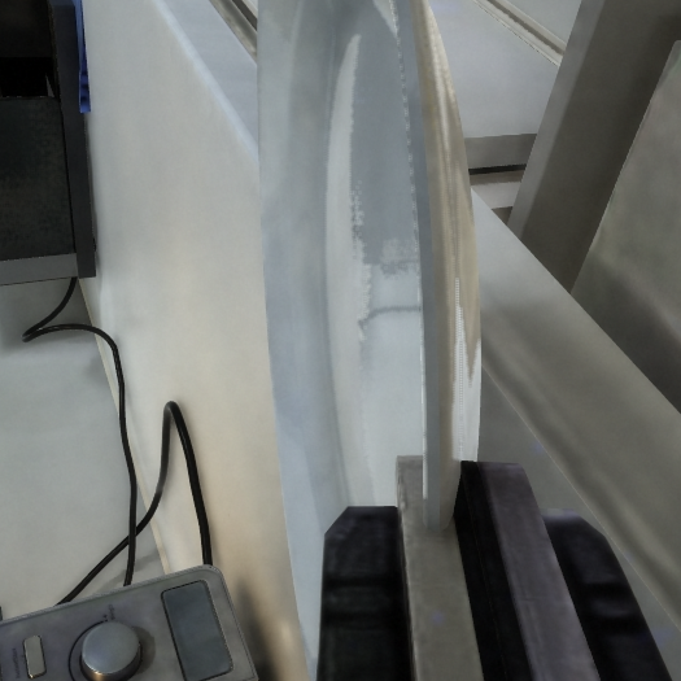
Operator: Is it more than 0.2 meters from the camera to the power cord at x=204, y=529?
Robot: yes
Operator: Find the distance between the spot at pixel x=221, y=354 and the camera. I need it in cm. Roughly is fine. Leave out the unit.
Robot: 46
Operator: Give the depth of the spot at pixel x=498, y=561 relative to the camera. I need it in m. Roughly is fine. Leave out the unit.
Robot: 0.06
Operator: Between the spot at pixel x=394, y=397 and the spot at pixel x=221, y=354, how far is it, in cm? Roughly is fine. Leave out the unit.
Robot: 32
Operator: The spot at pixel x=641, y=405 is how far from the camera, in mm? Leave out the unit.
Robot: 291
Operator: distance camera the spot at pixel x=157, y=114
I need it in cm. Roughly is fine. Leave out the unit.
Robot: 51
